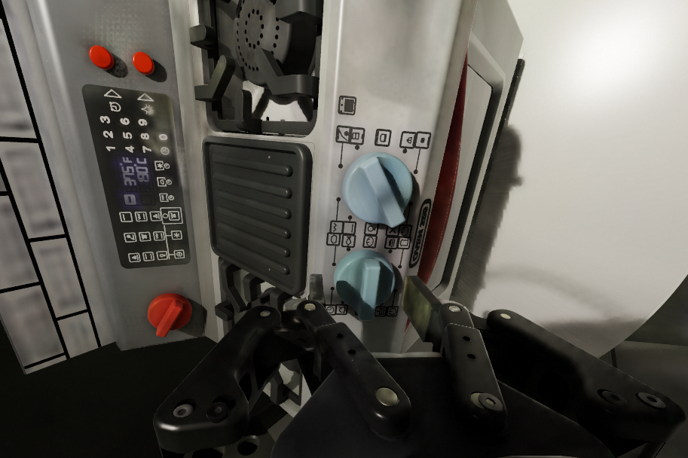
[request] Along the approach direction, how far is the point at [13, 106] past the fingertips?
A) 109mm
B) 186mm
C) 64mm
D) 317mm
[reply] A) 109mm
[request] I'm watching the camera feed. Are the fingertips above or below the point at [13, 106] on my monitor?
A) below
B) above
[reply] A) below
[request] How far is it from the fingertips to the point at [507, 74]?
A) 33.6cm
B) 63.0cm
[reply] A) 33.6cm
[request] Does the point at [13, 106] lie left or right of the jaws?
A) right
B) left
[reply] B) left
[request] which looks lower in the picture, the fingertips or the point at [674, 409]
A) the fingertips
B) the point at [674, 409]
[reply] B) the point at [674, 409]
